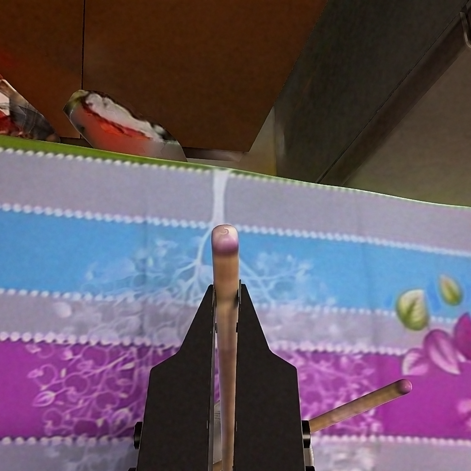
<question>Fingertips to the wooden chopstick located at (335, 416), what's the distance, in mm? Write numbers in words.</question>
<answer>one hundred seventy-seven millimetres</answer>
